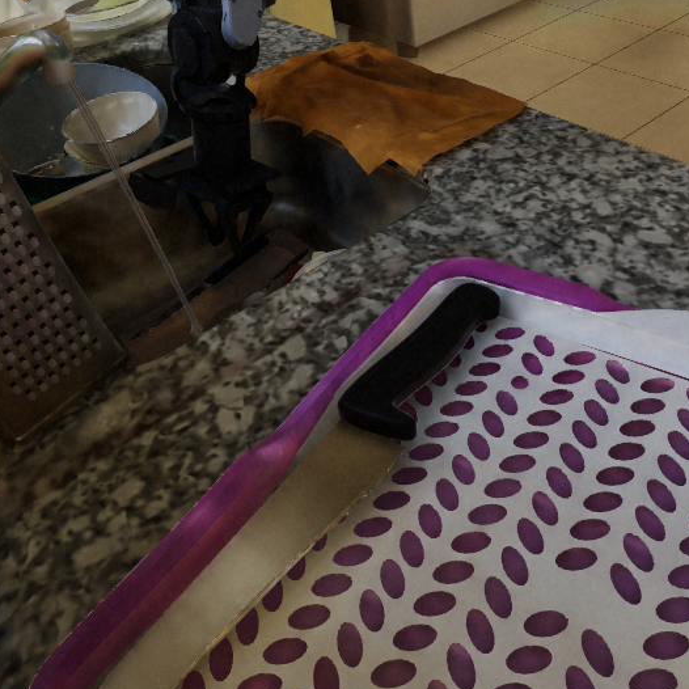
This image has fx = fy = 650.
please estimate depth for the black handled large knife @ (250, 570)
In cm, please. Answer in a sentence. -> From the lens, the black handled large knife @ (250, 570) is about 29.9 centimeters away.
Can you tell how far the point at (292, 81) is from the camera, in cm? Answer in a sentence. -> In camera coordinates, the point at (292, 81) has a depth of 73.6 centimeters.
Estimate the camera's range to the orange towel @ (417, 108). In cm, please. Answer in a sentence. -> The orange towel @ (417, 108) appears at a camera distance of 65.2 centimeters.
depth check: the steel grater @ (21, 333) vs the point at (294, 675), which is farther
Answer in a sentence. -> Of the steel grater @ (21, 333) and the point at (294, 675), the one farther from the camera is the steel grater @ (21, 333).
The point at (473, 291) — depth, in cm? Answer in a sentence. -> Seen from the camera, the point at (473, 291) lies at a depth of 40.6 centimeters.
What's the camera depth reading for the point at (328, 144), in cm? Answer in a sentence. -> Relative to the camera, the point at (328, 144) sits at a depth of 69.7 centimeters.
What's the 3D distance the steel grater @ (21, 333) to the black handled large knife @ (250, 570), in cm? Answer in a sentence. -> Taking depth into account, the steel grater @ (21, 333) and the black handled large knife @ (250, 570) are 19.9 centimeters apart.
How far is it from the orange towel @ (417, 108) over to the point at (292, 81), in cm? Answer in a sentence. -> From the orange towel @ (417, 108) to the point at (292, 81) it is 16.7 centimeters.
